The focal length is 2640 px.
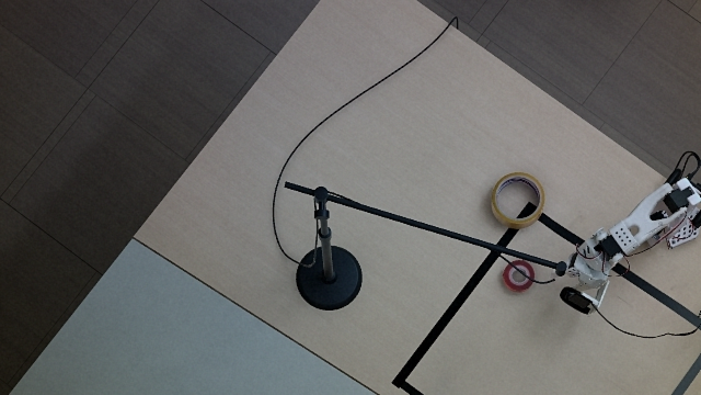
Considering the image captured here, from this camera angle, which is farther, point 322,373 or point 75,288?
point 75,288

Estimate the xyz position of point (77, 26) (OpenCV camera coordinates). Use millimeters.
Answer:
(-585, -365, 5653)

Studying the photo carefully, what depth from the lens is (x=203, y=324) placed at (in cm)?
474.2

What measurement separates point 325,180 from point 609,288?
0.549 meters

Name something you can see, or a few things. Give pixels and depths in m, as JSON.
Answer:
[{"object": "small red tape roll", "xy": [519, 288], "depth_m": 4.730}, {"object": "large yellow tape roll", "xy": [518, 176], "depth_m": 4.753}]

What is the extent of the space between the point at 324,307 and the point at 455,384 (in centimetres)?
27.1

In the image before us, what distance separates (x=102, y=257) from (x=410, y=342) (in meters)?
1.029

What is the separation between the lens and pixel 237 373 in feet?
15.484

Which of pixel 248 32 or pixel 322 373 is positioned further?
pixel 248 32

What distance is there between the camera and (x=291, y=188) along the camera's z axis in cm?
415.9

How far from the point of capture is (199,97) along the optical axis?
5.612 m

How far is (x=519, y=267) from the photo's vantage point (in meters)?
4.739

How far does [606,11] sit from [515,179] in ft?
3.228

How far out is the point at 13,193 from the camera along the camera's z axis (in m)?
5.566

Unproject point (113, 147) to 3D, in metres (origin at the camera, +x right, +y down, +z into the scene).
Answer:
(-0.502, -0.106, 5.587)

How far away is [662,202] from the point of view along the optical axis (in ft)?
15.084

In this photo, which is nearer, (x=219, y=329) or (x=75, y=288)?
(x=219, y=329)

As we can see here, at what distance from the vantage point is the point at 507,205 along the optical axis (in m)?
4.785
